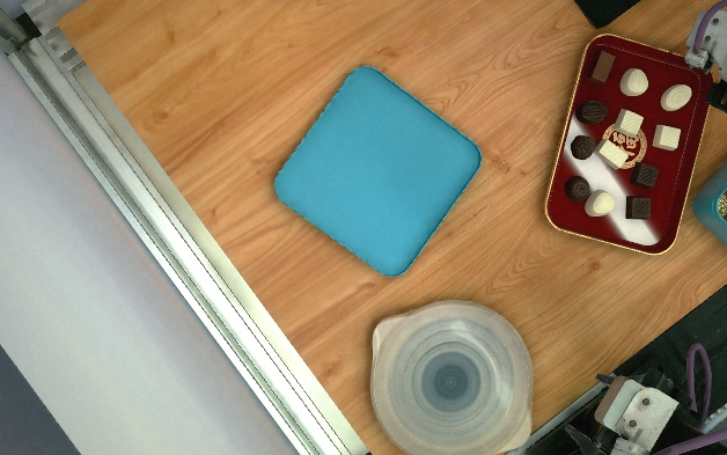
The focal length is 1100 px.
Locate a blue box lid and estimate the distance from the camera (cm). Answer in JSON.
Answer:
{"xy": [381, 177], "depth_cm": 126.5}

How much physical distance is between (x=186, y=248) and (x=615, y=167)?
51.4cm

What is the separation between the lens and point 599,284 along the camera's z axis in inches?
51.46

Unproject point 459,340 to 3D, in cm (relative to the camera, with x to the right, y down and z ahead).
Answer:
(11.1, 13.2, 127.6)

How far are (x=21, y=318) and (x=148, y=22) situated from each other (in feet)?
2.974

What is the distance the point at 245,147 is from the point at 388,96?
17.4 cm

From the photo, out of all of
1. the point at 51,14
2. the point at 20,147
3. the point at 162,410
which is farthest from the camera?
the point at 51,14

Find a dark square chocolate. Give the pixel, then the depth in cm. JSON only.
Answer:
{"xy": [638, 178], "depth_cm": 129.2}

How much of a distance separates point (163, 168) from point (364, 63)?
0.848ft

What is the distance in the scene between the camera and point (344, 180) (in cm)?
125.9

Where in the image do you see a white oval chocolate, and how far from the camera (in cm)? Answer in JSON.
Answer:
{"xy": [669, 98], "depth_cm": 129.9}

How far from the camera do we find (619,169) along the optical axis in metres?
1.304

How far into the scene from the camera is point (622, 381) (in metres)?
0.850

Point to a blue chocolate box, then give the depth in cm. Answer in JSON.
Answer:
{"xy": [704, 215], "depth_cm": 129.5}

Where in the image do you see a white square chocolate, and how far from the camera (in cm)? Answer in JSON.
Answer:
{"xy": [665, 137], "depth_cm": 129.5}

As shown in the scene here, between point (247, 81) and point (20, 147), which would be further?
point (247, 81)

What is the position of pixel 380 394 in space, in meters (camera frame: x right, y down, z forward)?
(0.019, 0.191, 1.255)

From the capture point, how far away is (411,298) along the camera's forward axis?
1.275m

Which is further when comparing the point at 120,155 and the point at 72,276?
the point at 120,155

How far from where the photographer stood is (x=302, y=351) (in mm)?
1258

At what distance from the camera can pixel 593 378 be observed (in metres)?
1.308

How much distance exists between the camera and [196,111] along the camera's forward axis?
1.237 meters
